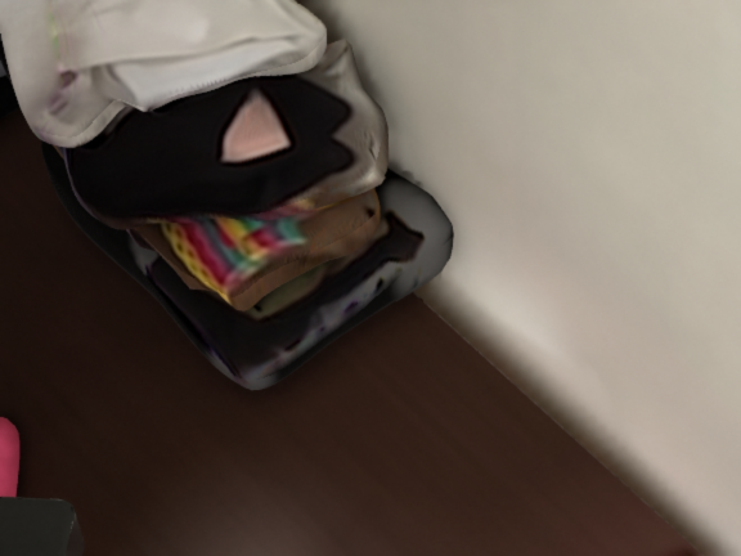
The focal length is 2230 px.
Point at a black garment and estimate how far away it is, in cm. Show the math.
Pixel: (149, 160)
Endpoints: (79, 202), (380, 108)
Apparent span = √((380 - 79)² + (202 - 108)²) = 315 px
Real span ≈ 18.9 cm
Depth = focal length · real span / apparent span = 2230 · 18.9 / 315 = 133.8 cm
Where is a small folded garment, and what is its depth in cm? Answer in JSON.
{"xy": [209, 249], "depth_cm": 134.5}
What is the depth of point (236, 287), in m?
1.35
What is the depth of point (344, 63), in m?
1.34
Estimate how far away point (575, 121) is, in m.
1.21
